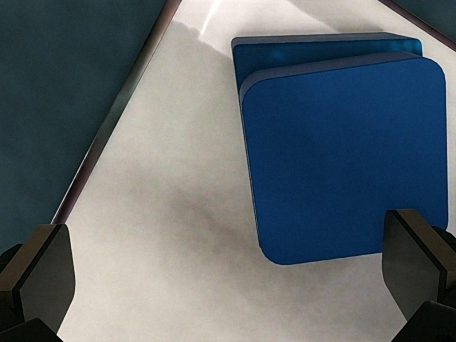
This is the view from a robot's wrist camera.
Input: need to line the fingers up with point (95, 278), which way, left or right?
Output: left
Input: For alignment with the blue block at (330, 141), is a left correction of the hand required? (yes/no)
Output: no
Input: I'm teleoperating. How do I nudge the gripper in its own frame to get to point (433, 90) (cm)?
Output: 6.3 to the right; 3.9 up; 2.1 forward
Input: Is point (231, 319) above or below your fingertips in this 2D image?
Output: below
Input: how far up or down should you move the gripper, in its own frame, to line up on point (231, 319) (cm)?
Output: 7.9 down
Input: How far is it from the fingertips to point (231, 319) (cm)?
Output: 11.3
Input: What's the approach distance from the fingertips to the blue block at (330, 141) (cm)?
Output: 2.1
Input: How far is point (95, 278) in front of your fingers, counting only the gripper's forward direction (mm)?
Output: 81
